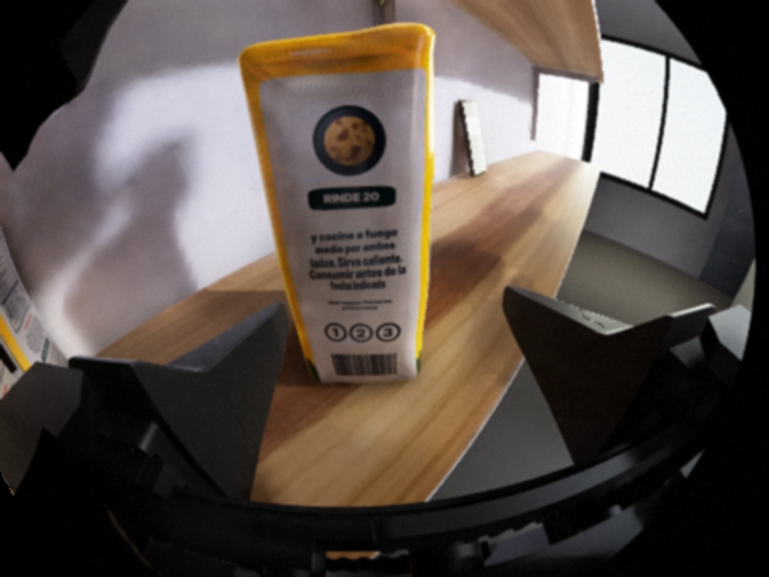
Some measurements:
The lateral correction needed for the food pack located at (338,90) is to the left.
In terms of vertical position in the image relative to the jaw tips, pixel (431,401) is further down.
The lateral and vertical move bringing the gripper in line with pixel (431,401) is 2.5cm right and 8.0cm down.
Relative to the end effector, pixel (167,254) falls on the left.
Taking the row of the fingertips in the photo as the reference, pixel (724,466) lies below it.
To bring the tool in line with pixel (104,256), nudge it left.
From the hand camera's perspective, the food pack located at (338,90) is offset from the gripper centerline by 8.1cm up.
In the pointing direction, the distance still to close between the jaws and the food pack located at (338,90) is 1.1cm.
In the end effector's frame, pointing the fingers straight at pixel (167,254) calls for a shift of 21.1cm left and 1.5cm down.
